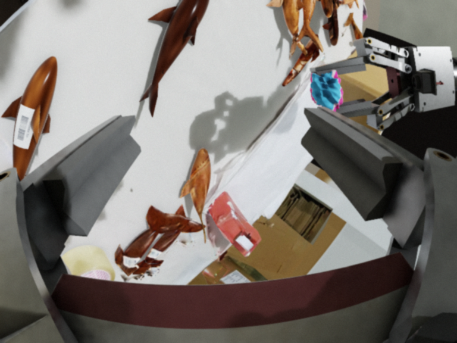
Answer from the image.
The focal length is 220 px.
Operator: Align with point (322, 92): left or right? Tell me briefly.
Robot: Going by the photo, right.
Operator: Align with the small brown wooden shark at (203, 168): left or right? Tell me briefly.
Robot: Going by the photo, left.
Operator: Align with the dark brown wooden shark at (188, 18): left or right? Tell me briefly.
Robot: Going by the photo, left.
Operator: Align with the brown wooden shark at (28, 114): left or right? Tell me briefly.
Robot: Going by the photo, left.
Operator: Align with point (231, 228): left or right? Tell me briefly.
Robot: Going by the photo, right.
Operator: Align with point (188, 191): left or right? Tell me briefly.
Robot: Going by the photo, left.
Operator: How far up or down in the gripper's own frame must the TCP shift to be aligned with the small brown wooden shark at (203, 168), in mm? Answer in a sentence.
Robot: Go 153 mm down.
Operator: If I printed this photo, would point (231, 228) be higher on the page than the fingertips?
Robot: No.
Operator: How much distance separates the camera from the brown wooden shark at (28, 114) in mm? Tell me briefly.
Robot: Depth: 151 mm.
